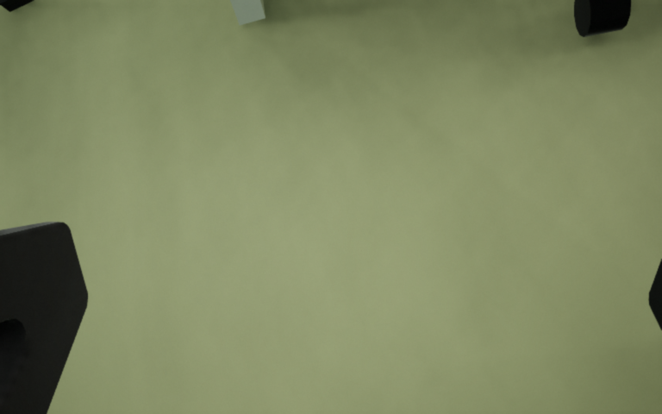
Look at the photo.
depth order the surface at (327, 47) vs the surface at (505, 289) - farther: The surface at (327, 47)
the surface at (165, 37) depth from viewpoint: 28 inches
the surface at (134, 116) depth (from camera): 27 inches
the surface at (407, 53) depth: 24 inches
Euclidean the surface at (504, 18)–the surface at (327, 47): 9 inches
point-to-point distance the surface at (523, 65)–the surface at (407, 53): 6 inches
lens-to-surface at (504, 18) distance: 24 inches
